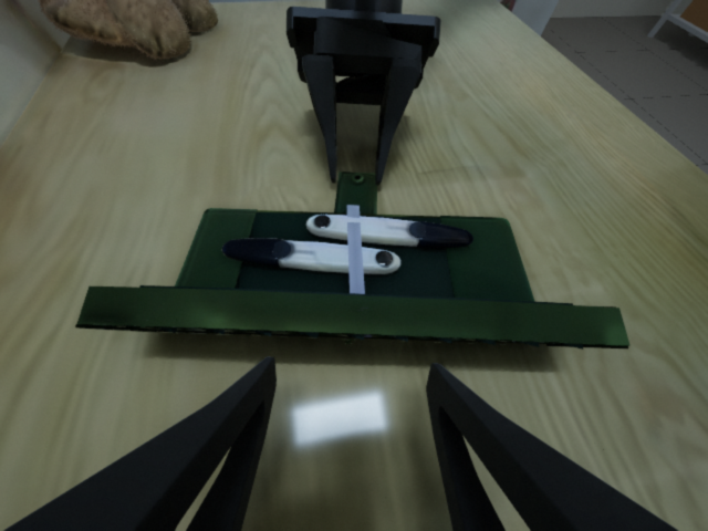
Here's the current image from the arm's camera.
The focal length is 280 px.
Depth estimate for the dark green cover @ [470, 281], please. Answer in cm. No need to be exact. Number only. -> 18
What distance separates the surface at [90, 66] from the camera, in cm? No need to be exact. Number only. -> 30
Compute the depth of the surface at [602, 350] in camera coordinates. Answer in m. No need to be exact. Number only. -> 0.17
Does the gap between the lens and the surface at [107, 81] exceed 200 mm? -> yes
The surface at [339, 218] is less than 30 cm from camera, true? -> yes
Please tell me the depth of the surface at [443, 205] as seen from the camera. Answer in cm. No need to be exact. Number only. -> 22
